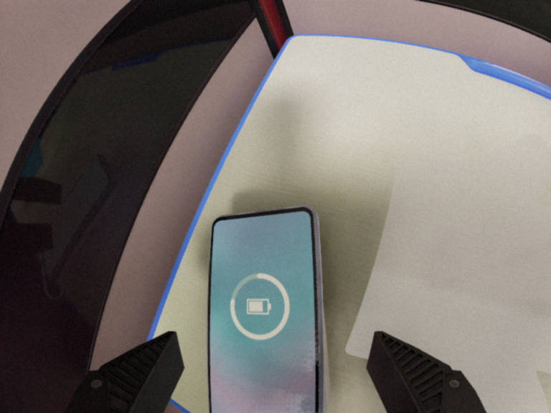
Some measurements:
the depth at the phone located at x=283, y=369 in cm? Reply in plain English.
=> In camera coordinates, the phone located at x=283, y=369 has a depth of 12.4 cm.
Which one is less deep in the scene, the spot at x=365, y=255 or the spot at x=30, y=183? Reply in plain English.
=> Looking at the spot at x=365, y=255 and the spot at x=30, y=183, what sits nearer the lens is the spot at x=30, y=183.
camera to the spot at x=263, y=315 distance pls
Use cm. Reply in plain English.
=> The spot at x=263, y=315 appears at a camera distance of 13.9 cm.
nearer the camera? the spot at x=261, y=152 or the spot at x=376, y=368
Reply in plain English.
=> Comparing the spot at x=261, y=152 and the spot at x=376, y=368, the smaller distance from the camera belongs to the spot at x=376, y=368.
